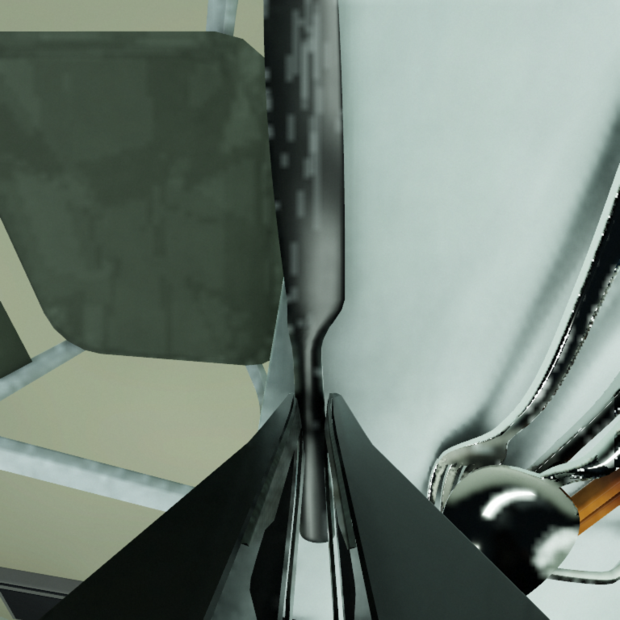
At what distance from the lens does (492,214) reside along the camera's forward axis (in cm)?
7.6

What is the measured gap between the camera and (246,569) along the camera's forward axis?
40 millimetres

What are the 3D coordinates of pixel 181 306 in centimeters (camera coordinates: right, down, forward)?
(-20.3, -0.6, 42.3)

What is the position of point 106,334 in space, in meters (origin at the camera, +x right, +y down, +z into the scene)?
(-0.349, 0.042, 0.461)

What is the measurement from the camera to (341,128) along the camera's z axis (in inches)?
2.42

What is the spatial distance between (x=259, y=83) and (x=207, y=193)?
0.446 ft

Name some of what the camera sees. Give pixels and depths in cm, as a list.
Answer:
- silver spoon [600, 578]: 11.5 cm
- silver fork [558, 366]: 7.7 cm

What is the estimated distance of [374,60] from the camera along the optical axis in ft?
0.209

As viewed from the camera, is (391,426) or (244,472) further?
(391,426)

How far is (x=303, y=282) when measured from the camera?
0.076 m

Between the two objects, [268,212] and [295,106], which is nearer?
[295,106]

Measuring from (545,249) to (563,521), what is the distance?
0.341 ft

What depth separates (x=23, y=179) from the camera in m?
0.358

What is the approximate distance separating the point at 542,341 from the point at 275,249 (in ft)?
1.080

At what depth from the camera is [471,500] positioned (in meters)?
0.119

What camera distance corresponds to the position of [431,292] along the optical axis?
0.287 ft

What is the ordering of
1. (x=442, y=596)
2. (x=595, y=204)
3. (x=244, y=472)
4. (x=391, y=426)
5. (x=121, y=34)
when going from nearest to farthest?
(x=442, y=596)
(x=244, y=472)
(x=595, y=204)
(x=391, y=426)
(x=121, y=34)

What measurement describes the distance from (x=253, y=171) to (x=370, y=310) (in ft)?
1.005
